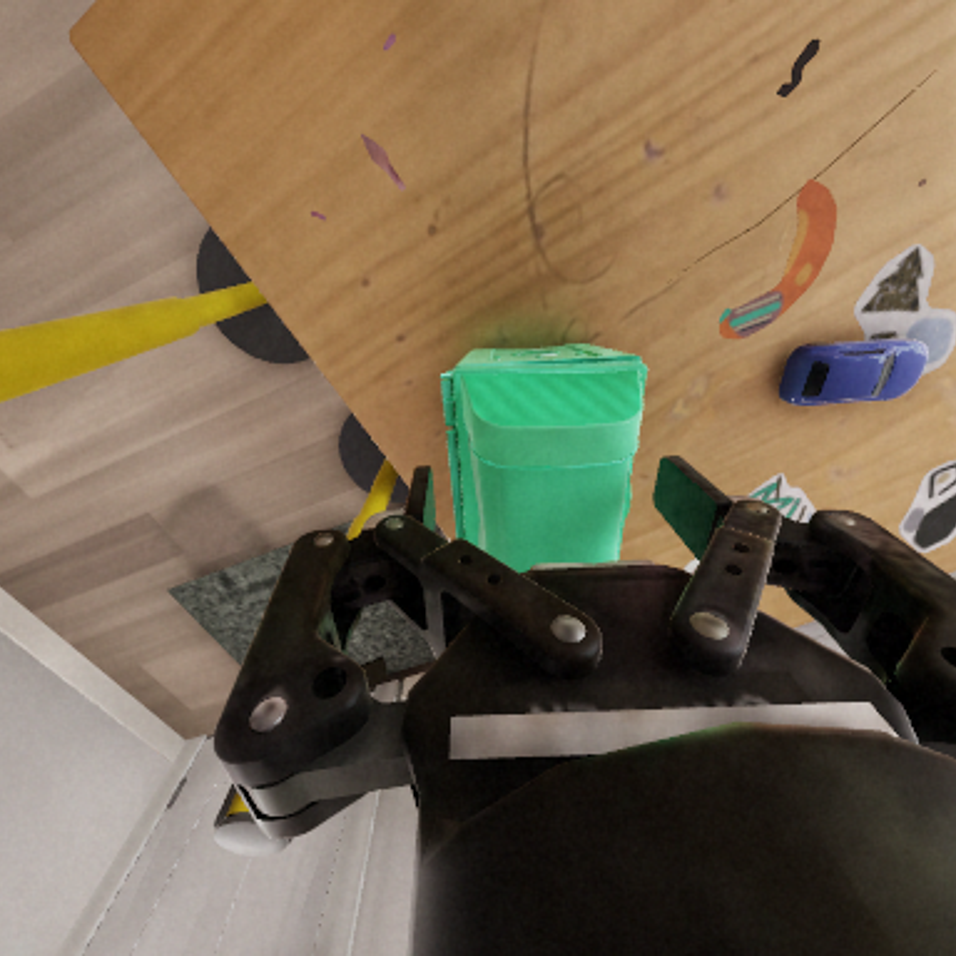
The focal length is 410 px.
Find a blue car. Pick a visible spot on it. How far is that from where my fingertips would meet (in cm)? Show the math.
Where the fingertips would meet: at (543, 463), depth ≈ 16.7 cm
Blue car: at (904, 359), depth ≈ 20.8 cm
Forward = object depth - fingertip depth = 20.8 - 16.7 = 4.1 cm
Right of the fingertips ≈ 19.3 cm
Down from the fingertips ≈ -5.5 cm
Total distance = sqrt(forward^2 + right^2 + down^2) = sqrt(4.1^2 + 19.3^2 + (-5.5)^2) = 20.5 cm
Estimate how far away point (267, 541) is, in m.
1.385
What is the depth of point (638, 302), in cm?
21.1
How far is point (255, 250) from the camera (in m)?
0.200
